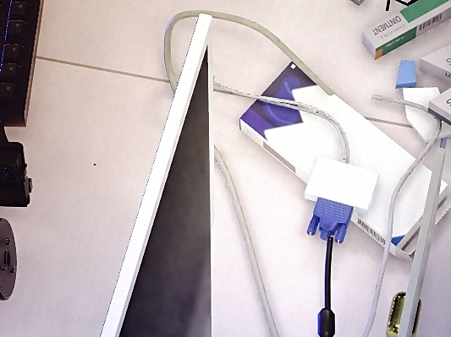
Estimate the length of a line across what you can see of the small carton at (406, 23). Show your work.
True size: about 2.9 cm
Endpoints: (399, 10), (414, 37)
Size in pixels = sqrt((414 - 399)^2 + (37 - 10)^2) = 31 px
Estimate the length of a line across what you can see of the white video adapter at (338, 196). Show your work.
True size: about 7.2 cm
Endpoints: (325, 240), (348, 164)
Size in pixels = sqrt((348 - 325)^2 + (240 - 164)^2) = 79 px
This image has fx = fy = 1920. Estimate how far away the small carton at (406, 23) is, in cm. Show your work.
Distance from the camera = focal length * true size / size in pixels = 1920 * 2.9 / 31 = 179.6 cm
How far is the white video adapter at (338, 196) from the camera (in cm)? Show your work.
Distance from the camera = focal length * true size / size in pixels = 1920 * 7.2 / 79 = 175.0 cm
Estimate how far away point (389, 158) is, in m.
1.69
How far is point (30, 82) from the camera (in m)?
1.62
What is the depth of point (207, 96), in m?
1.24
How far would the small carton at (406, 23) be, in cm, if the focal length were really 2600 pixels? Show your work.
Distance from the camera = focal length * true size / size in pixels = 2600 * 2.9 / 31 = 243.2 cm
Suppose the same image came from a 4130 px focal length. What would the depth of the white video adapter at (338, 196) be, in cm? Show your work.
Distance from the camera = focal length * true size / size in pixels = 4130 * 7.2 / 79 = 376.4 cm
